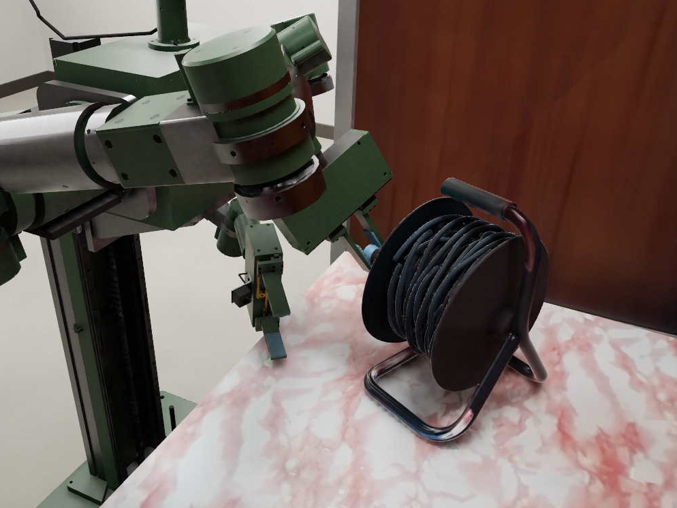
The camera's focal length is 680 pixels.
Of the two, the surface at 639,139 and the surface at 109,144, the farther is the surface at 639,139.
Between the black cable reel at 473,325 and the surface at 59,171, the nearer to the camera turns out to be the surface at 59,171.
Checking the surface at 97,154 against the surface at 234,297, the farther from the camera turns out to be the surface at 234,297.
